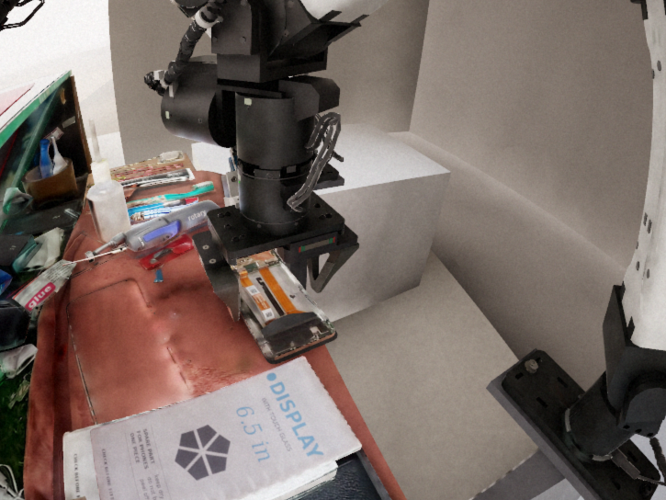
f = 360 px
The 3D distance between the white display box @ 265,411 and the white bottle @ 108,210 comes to thirty-three centimetres.
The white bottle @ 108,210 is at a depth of thirty-nine centimetres.
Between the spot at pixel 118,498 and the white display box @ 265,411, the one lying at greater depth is the white display box @ 265,411.
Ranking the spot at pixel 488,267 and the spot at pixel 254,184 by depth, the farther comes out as the spot at pixel 488,267.
